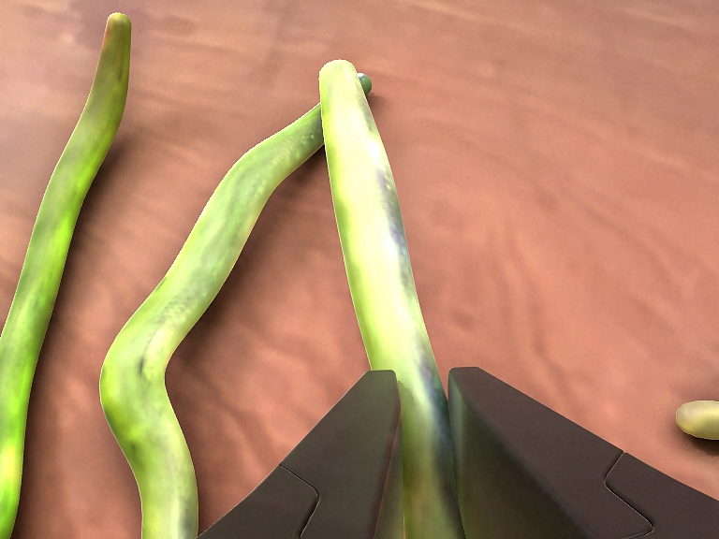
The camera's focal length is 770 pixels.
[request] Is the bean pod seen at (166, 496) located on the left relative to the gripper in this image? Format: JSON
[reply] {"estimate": true}
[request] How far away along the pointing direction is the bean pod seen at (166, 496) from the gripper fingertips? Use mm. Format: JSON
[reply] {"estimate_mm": 16}
